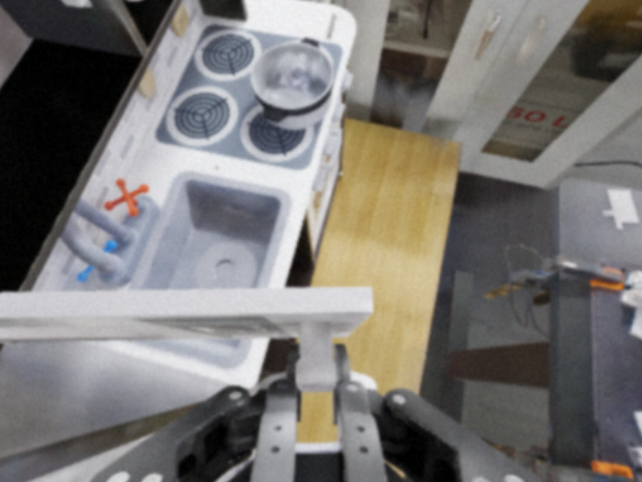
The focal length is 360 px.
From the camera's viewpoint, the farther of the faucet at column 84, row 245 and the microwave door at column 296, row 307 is the faucet.
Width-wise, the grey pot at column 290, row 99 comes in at 5.0 in.
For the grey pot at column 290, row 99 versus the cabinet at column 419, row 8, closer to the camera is the grey pot.
